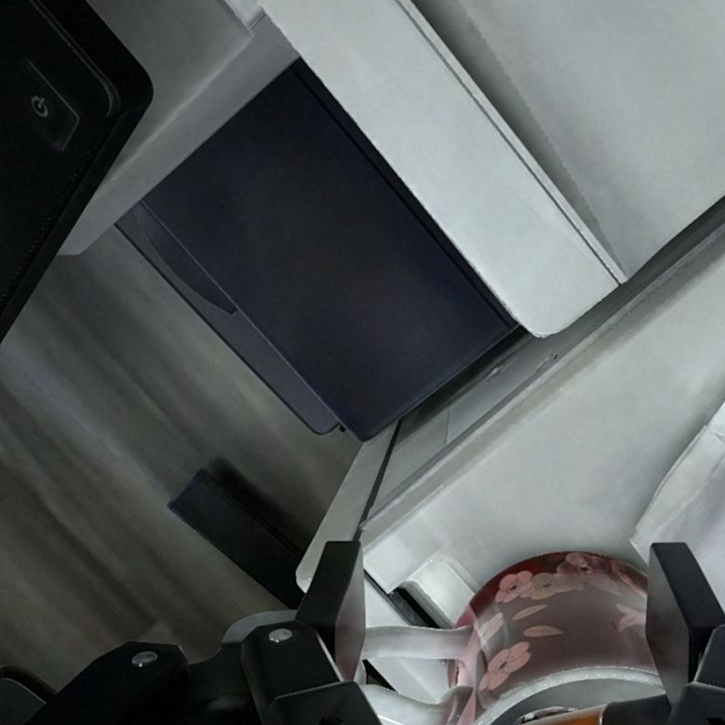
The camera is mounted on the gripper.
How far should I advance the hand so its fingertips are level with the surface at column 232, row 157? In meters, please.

About 0.304 meters along the axis.

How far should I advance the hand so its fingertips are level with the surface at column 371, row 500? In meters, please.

About 0.216 meters along the axis.

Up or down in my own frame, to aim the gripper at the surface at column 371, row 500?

It's down.

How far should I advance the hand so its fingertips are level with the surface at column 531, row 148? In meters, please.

About 0.101 meters along the axis.

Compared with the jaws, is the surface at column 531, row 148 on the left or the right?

Right, no doubt.

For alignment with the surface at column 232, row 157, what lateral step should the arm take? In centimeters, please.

From here, 13.0 centimeters left.

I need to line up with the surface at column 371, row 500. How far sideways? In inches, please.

It comes to 2.1 inches left.

